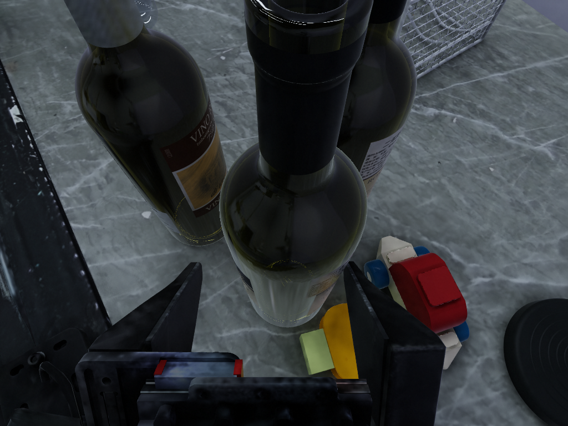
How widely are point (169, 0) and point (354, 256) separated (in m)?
0.471

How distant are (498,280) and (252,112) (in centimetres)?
33.1

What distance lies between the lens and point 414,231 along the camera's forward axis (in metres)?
0.372

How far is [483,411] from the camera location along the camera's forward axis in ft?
0.986

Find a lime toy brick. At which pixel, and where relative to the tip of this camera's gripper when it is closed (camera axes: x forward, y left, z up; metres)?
(319, 360), offset (0.074, -0.035, -0.079)

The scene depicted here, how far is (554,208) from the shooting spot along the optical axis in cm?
38.5

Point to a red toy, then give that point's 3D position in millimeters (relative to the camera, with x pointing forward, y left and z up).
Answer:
[417,294], at (278, -107, -65)

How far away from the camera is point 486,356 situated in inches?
12.57

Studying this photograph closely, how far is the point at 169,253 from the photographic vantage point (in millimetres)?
358

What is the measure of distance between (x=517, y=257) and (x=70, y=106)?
0.546 m

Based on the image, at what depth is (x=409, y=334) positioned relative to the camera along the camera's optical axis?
0.140 metres

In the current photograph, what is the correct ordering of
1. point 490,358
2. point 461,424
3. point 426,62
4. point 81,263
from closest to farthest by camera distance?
point 461,424
point 490,358
point 81,263
point 426,62

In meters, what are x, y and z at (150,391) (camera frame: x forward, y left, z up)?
(0.122, 0.047, -0.062)

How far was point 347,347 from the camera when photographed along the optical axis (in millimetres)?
291

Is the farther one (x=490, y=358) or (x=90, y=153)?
(x=90, y=153)

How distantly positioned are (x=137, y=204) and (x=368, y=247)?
0.252 meters

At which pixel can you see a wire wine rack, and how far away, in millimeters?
[490,21], 467 millimeters

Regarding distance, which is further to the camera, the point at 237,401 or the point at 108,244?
the point at 108,244

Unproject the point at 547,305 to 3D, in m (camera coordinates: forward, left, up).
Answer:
(0.322, -0.243, -0.086)

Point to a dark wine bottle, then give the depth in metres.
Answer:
[310, 238], 0.145 metres

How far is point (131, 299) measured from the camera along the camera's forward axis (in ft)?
1.107
